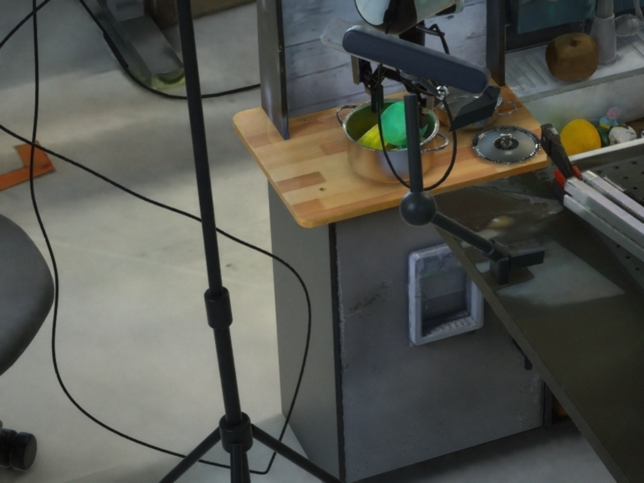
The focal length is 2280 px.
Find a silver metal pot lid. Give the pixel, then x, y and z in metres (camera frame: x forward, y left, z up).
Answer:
(527, 142), at (3.235, -0.292, 0.141)

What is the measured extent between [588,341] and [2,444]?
121.4cm

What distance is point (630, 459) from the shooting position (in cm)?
249.7

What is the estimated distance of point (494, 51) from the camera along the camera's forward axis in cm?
334.7

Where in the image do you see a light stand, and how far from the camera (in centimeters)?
[241, 436], 300.0 centimeters

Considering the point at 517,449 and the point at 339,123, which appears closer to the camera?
the point at 339,123

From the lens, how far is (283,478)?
3.539m

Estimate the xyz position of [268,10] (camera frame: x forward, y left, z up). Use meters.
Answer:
(3.188, 0.075, 0.324)

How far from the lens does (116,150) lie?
4.296 metres

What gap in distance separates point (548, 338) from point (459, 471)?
0.902 metres

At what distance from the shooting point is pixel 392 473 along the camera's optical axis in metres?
3.540

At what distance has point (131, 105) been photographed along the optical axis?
4421 millimetres

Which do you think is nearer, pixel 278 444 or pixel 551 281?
pixel 551 281

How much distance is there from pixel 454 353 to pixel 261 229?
79.0 cm

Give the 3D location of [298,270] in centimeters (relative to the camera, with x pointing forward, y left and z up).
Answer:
(335.6, 3.5, -4.2)

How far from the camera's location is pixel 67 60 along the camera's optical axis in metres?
4.563

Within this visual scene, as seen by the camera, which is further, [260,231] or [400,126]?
[260,231]

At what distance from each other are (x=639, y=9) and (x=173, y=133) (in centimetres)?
122.1

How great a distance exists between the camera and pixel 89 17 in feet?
15.406
